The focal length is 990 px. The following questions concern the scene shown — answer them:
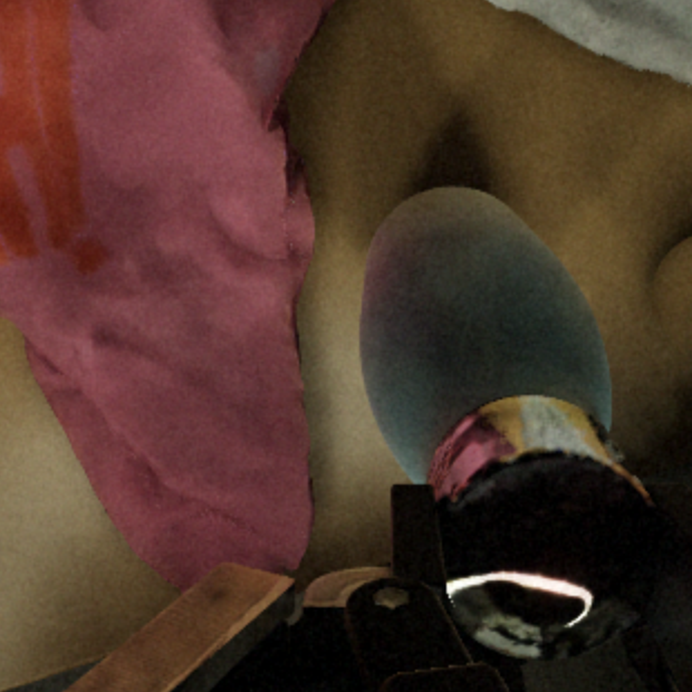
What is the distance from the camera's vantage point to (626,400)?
44.9 cm

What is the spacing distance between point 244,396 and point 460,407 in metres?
0.237

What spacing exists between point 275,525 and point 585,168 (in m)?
0.206

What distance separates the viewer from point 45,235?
0.375 meters

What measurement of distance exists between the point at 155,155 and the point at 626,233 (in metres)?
0.198

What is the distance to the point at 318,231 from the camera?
427mm

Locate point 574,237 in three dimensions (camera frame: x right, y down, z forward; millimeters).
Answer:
(99, -46, 426)

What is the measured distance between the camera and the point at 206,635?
0.351 feet

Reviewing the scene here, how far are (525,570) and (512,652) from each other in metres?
0.017

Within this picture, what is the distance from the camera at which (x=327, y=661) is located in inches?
4.62

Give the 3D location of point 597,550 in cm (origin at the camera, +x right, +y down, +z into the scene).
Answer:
(3.9, 3.2, 15.1)

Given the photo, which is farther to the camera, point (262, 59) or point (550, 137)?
point (550, 137)

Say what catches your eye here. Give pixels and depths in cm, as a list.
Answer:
- bottle (478, 342): 20.7 cm

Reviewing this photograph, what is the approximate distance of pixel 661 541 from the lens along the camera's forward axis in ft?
0.497

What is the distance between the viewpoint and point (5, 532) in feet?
1.553

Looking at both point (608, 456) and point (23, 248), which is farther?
point (23, 248)

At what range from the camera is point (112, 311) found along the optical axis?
38.8cm

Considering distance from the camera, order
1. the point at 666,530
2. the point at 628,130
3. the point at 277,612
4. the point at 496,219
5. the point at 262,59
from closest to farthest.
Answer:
the point at 277,612 < the point at 666,530 < the point at 496,219 < the point at 262,59 < the point at 628,130
